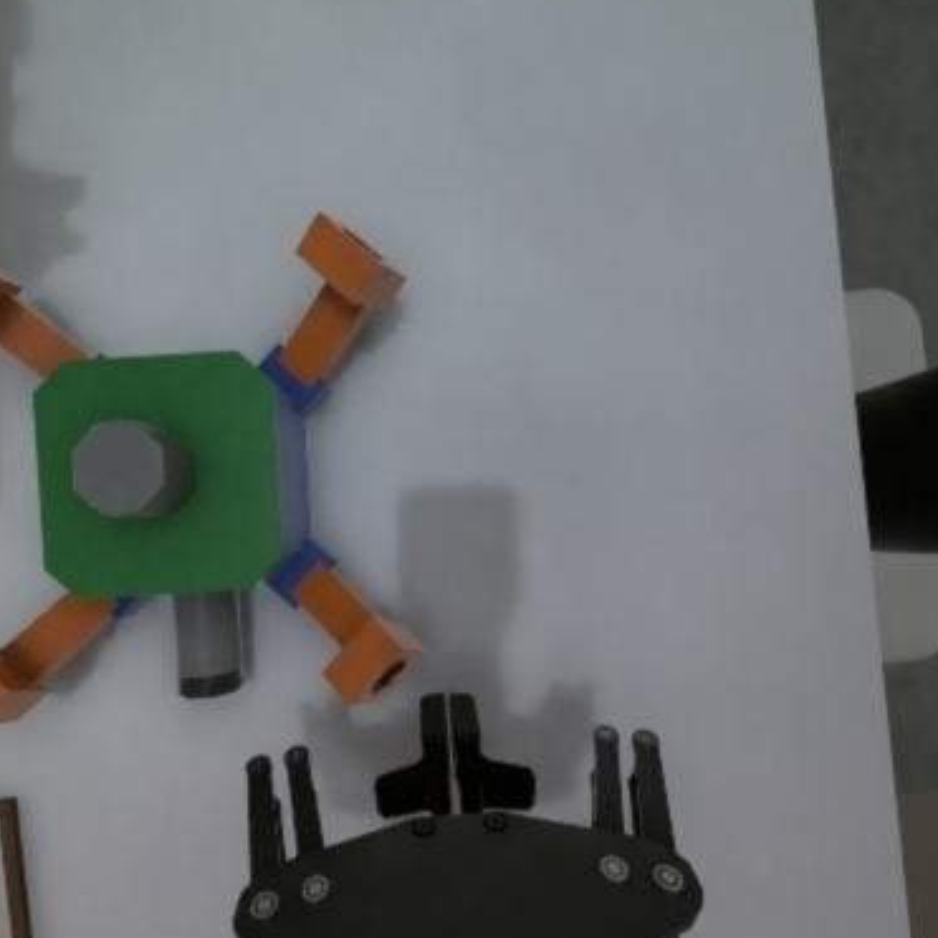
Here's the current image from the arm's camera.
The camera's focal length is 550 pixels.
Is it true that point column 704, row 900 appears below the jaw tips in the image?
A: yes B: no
A

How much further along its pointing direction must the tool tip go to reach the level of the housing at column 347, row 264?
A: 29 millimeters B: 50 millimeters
A

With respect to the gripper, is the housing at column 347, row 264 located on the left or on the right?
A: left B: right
A

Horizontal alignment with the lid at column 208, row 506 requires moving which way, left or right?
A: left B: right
A

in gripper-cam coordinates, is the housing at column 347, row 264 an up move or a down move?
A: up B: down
A

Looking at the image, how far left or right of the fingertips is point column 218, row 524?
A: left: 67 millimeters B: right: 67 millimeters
A

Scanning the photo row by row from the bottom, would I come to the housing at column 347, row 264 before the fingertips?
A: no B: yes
A

